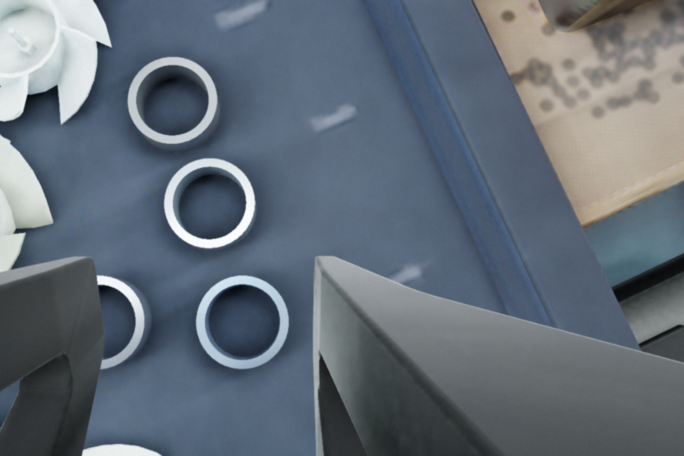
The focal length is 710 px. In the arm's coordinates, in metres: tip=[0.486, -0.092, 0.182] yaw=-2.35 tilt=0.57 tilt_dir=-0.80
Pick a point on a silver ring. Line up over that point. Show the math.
Silver ring: pixel (144, 80)
Where the gripper would land: (242, 314)
Error right in the image ≈ -0.026 m
Error up in the image ≈ 0.062 m
Image right, in the arm's axes = (cos(yaw), sin(yaw)) = (cos(-2.35), sin(-2.35)) = (-0.703, -0.711)
Image up, in the arm's axes = (-sin(yaw), cos(yaw)) = (0.711, -0.703)
Move = error right × image right + error up × image up = -0.026 × (-0.703, -0.711) + 0.062 × (0.711, -0.703) = (0.062, -0.025) m
Target = tip + move = (0.486, -0.092) + (0.062, -0.025) = (0.548, -0.117) m
Length of the move = √(0.062² + (-0.025)²) = 0.067 m
Lined up to begin with (within 0.02 m)? 0.067 ≥ 0.02, so no
